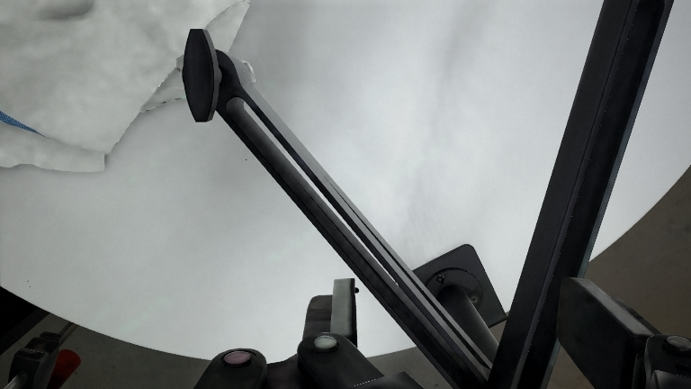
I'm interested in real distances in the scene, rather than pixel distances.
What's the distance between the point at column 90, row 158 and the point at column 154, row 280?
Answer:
About 12.2 cm
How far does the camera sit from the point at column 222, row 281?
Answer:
About 48.9 cm
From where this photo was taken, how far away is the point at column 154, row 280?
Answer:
About 48.6 cm
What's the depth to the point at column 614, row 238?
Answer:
About 49.1 cm
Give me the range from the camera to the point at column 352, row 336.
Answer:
About 12.4 cm
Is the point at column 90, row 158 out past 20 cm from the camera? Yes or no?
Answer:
Yes
